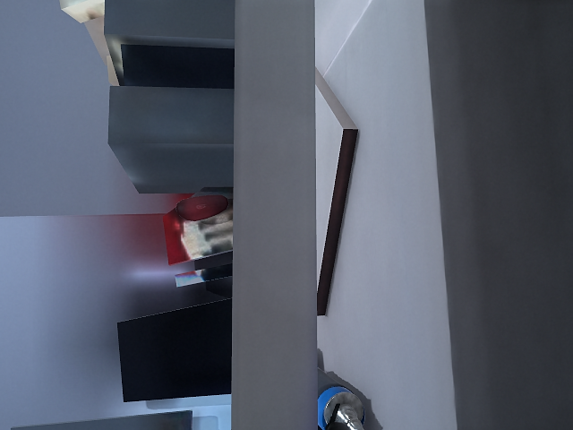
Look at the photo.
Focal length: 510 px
What's the length of the vector from pixel (x=298, y=406) to the light grey panel at (x=273, y=126)?
Straight line: 4.0 cm.

How much distance separates the camera from the light grey panel at (x=273, y=126)?
Depth: 7.6 cm.

How far from the camera would you say pixel (x=344, y=405) is?
Looks like 38.3 cm.

